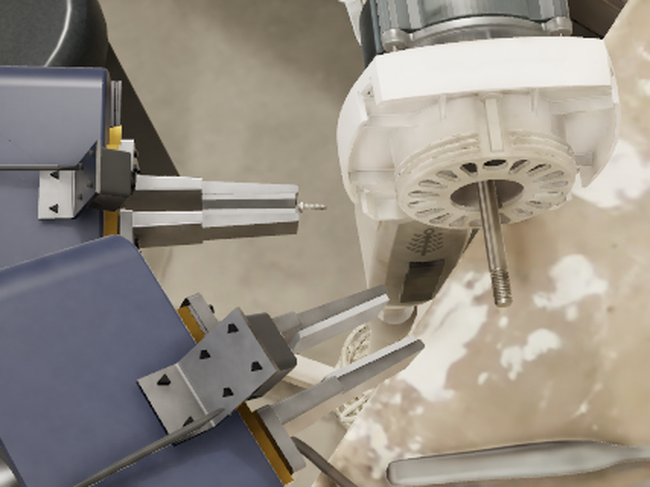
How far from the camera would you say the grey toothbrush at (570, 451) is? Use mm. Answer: 627 millimeters
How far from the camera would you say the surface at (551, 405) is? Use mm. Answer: 645 millimeters
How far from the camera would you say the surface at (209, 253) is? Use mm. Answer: 1553 millimeters
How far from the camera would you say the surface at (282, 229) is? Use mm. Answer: 653 millimeters
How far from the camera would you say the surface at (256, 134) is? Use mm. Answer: 1610 millimeters
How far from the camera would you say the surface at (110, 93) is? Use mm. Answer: 675 millimeters
